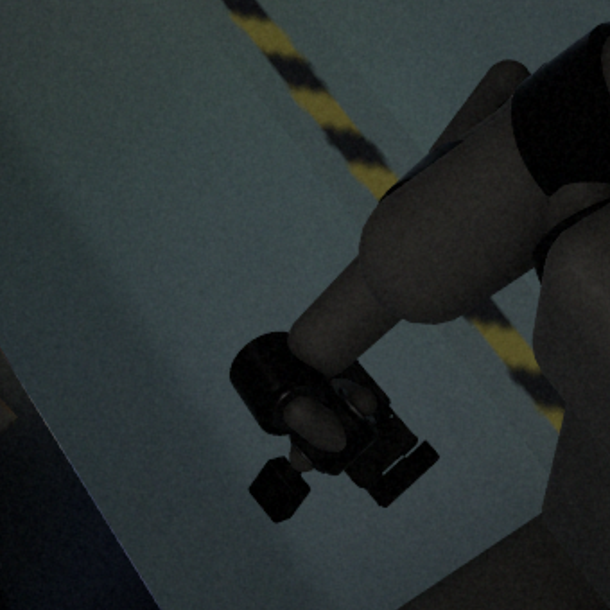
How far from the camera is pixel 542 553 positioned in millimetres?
1768

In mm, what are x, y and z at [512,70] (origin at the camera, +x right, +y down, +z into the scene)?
(149, -168, 1159)

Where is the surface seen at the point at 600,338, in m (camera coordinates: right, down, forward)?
(0.146, 0.016, 0.788)

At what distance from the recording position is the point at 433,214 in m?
0.899

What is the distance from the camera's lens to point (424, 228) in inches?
35.60

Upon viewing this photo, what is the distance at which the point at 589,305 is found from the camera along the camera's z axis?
0.789 metres

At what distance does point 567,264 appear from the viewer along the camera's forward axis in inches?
31.36

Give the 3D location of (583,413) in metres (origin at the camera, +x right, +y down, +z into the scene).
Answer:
(0.151, 0.058, 0.856)

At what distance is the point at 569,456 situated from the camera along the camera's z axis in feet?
3.318

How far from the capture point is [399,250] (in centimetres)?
91.7

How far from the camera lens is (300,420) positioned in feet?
3.975

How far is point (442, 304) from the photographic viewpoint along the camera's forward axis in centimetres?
92.5
